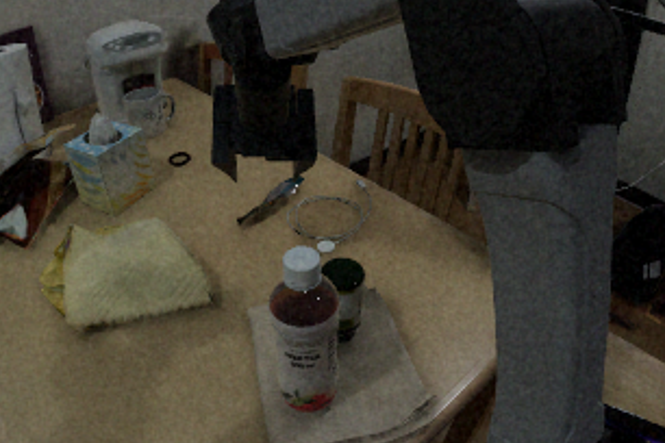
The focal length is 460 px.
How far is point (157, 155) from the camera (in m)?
1.00
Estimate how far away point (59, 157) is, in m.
1.02
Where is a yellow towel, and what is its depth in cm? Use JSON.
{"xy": [142, 270], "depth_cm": 61.9}
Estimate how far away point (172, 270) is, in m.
0.62
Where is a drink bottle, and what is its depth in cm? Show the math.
Pixel: (296, 357)
Edges: (275, 343), (336, 343)
Apparent size = 336 - 275 = 61 px
Actual size: about 5.5 cm
Depth = focal length * actual size / apparent size = 460 * 5.5 / 61 = 41.5 cm
